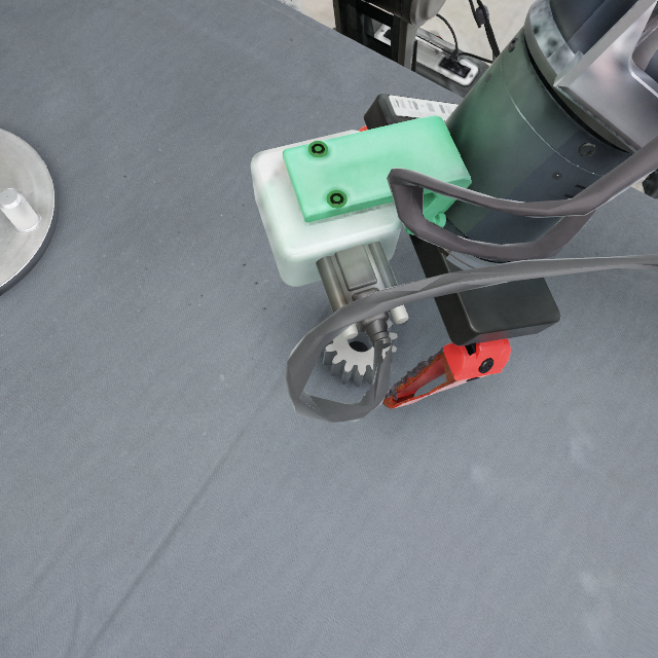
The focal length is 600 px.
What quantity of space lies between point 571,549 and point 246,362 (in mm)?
209

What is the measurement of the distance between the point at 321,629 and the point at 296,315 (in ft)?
0.571

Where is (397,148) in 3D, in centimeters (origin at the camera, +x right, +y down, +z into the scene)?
(2.2, -5.9, 19.5)

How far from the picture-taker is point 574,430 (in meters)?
0.350

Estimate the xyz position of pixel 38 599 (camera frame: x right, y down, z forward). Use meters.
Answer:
(-0.147, 0.137, 0.303)

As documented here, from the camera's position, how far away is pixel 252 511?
0.324 meters

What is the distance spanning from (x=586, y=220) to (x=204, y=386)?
0.232 meters

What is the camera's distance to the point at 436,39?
3.989 ft

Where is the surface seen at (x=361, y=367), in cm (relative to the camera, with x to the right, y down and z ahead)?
(1.8, 2.1, 33.0)

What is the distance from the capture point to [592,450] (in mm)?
346

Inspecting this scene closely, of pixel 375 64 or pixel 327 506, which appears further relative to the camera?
pixel 375 64

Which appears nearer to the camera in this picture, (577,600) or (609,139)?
(609,139)

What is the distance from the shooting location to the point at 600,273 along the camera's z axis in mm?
389

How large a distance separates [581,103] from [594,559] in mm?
259

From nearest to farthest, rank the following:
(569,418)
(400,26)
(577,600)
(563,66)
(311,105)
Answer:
1. (563,66)
2. (577,600)
3. (569,418)
4. (311,105)
5. (400,26)

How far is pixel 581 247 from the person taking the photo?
1.296 ft

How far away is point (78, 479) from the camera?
0.325 m

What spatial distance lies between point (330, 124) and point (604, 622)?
34.7cm

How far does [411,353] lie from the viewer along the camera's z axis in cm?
36.2

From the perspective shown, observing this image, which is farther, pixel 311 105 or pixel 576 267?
pixel 311 105

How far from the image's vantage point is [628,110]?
156 mm

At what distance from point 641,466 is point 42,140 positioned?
430 mm

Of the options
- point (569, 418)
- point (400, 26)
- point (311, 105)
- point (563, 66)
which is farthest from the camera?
point (400, 26)
